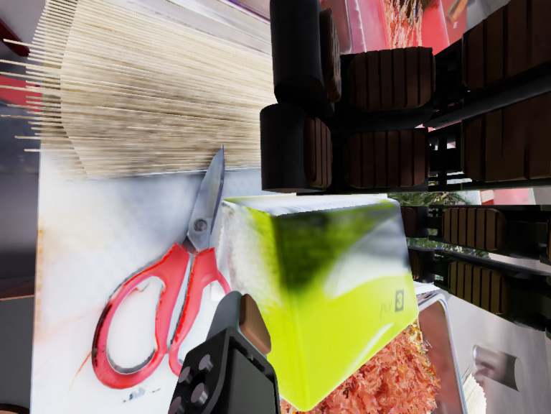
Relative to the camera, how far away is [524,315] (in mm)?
73

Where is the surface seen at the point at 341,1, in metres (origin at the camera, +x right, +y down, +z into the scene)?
(0.101, -0.317, 0.288)

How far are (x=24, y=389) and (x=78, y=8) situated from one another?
514mm

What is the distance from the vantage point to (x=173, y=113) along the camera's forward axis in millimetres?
180

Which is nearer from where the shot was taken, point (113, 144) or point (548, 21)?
point (548, 21)

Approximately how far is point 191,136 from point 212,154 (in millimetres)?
26

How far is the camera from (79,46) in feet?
0.505

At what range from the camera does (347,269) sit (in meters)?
0.086

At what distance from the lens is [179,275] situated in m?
0.163

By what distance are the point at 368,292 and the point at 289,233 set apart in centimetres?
5.5

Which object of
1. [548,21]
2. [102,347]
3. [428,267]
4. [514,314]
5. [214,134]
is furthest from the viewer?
[214,134]

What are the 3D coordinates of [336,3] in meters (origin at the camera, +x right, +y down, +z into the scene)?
(0.095, -0.320, 0.294)

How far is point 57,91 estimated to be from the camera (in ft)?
0.469

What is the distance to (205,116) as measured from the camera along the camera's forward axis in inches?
7.64

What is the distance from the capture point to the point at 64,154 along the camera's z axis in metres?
0.144

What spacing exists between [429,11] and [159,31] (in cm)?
61.0

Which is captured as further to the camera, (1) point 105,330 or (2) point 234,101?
(2) point 234,101

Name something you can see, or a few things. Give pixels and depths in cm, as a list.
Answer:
- green tissue pack (300,269): 7.3 cm
- red handled scissors (201,274): 17.1 cm
